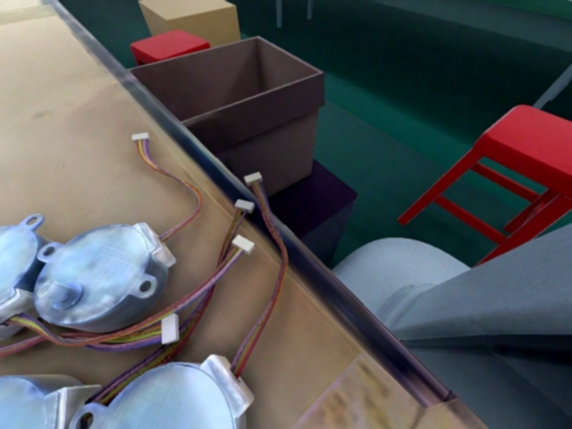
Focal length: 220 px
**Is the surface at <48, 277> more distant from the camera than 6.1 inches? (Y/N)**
N

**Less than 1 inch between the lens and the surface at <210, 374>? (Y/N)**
N

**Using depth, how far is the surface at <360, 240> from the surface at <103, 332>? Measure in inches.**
around 37.4 inches

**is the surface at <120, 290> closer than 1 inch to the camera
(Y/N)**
N

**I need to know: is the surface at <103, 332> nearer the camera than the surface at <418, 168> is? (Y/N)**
Y

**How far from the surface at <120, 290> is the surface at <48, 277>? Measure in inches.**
around 1.1 inches

